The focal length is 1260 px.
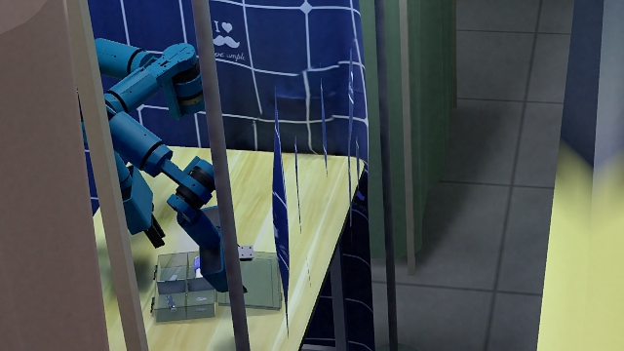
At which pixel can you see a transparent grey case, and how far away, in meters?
(183, 293), 2.709 meters

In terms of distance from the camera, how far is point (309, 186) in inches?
119.69

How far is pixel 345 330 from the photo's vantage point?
3.341 m

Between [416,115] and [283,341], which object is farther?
[416,115]

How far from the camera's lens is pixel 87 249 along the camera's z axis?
135.8cm

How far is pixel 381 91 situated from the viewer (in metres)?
3.095

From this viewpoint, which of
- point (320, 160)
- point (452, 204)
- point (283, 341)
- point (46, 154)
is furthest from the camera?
point (452, 204)

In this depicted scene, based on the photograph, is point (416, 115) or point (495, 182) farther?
point (495, 182)

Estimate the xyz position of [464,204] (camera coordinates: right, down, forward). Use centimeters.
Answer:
(51.7, 9.7, 425.6)

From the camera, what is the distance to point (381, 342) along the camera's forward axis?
3.673m

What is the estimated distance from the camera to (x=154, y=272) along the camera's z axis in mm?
2737

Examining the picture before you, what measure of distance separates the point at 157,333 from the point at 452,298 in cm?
143.5

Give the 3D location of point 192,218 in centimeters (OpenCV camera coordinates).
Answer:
(-21.6, 7.8, 226.8)

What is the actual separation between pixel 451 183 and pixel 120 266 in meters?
2.980

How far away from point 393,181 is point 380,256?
28.0 cm

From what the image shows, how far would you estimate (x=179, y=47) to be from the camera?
2786 mm

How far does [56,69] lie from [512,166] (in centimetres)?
334.8

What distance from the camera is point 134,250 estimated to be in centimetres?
286.3
